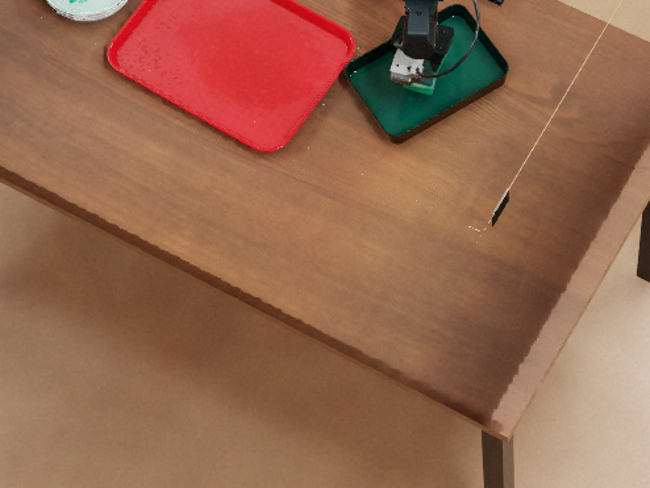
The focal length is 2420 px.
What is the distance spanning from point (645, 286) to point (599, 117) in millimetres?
774

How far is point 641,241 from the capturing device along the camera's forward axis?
16.297 ft

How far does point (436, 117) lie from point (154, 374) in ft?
3.370

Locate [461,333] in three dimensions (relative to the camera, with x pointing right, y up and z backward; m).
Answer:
(0.241, -0.158, -4.270)

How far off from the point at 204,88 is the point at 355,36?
0.302 metres

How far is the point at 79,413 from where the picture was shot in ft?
16.697

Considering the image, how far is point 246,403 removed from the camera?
5071mm

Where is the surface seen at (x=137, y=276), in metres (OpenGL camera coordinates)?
(-0.404, -0.071, -5.217)

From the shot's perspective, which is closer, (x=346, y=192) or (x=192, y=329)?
(x=346, y=192)

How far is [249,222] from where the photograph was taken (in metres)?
4.396

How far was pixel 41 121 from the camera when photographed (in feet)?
14.829

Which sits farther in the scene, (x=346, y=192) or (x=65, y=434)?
(x=65, y=434)

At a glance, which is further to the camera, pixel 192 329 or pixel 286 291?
pixel 192 329

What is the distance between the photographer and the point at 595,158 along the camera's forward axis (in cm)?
439.9

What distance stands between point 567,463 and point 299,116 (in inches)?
39.36

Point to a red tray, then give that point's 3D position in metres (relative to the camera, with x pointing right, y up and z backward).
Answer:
(273, 74), at (-0.097, 0.318, -4.523)

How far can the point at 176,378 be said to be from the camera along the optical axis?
5107mm

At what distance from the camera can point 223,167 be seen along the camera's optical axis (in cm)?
444.9
